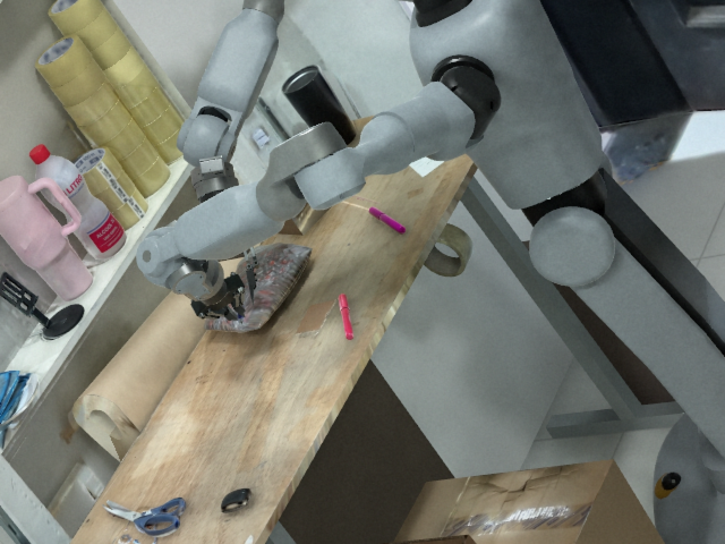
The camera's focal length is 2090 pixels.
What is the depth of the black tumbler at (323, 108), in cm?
407.8
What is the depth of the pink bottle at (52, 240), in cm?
377.9
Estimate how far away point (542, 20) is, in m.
3.40
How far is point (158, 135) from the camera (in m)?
4.00
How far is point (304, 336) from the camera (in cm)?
369.0
